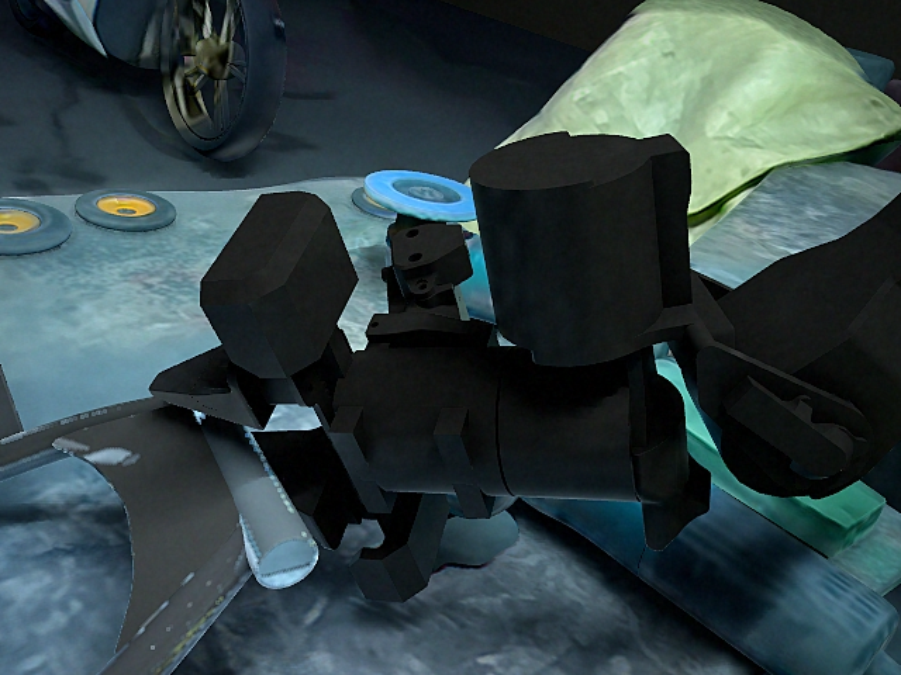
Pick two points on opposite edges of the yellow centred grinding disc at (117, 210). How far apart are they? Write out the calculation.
Actual size ~ 8.2 cm
Edges: (76, 210), (175, 210)
Size in the image = 175 - 76 = 99 px
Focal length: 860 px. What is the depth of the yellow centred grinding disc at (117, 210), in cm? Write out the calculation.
Depth = focal length * actual size / size in the image = 860 * 8.2 / 99 = 71.2 cm
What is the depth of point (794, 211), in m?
1.060
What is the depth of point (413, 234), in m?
0.367
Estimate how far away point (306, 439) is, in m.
0.383
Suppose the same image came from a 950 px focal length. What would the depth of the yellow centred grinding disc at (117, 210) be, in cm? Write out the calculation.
Depth = focal length * actual size / size in the image = 950 * 8.2 / 99 = 78.7 cm
